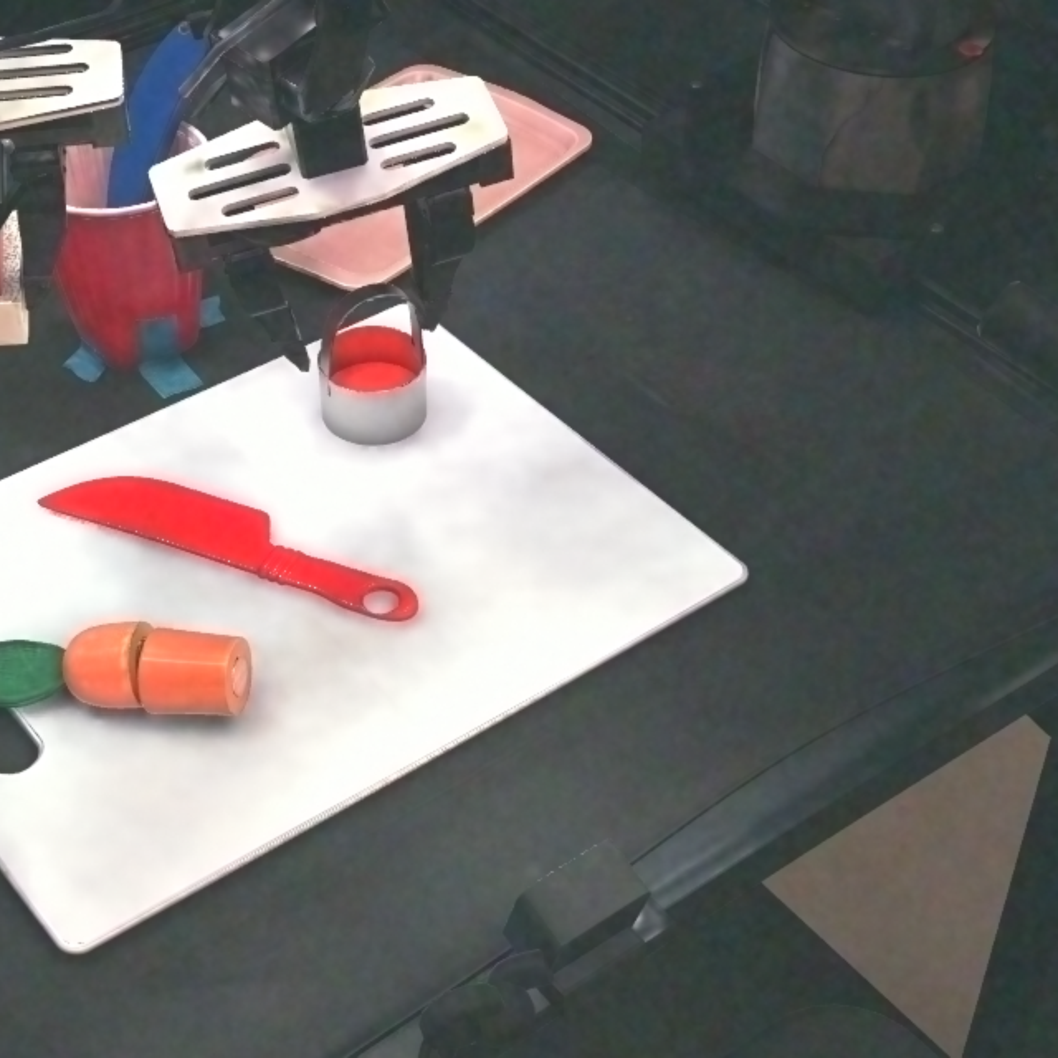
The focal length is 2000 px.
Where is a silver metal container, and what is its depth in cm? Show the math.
Pixel: (381, 417)
Opposite edges: (371, 284), (371, 445)
Size in pixels = 445 − 284 = 161 px
Physical size ≈ 8.2 cm
Depth = focal length × physical size ÷ size in pixels = 2000 × 8.2 ÷ 161 = 101.9 cm
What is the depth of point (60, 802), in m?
0.833
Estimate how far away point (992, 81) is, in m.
1.156
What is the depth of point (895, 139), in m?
1.080
